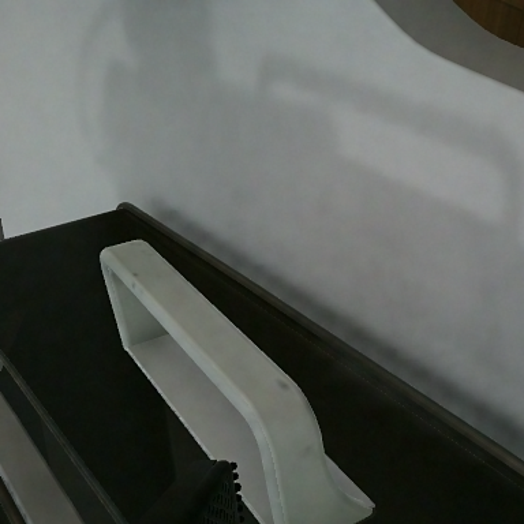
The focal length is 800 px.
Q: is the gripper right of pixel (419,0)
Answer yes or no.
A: No.
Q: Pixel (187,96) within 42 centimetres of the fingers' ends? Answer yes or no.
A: Yes.
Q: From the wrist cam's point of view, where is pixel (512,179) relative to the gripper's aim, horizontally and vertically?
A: Right 3 centimetres; up 3 centimetres.
